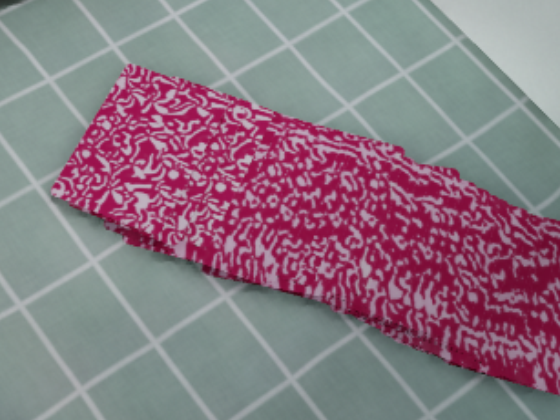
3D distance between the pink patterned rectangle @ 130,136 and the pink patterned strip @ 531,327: 8.1 inches.
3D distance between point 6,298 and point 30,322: 0.6 inches.
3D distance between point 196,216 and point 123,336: 2.6 inches.
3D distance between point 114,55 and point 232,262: 5.2 inches.
